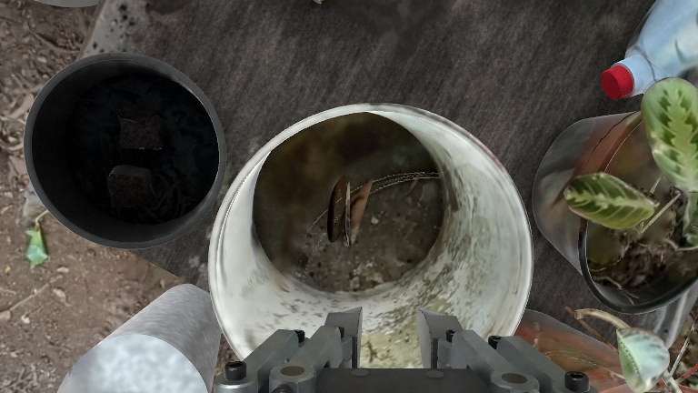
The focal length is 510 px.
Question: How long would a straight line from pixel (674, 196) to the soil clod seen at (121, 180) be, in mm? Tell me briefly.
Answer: 463 mm or so.

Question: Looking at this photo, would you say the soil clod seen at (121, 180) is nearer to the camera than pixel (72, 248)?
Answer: yes

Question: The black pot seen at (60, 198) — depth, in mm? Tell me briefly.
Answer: I'd estimate 385 mm.

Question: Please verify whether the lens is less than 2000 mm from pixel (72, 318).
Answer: yes

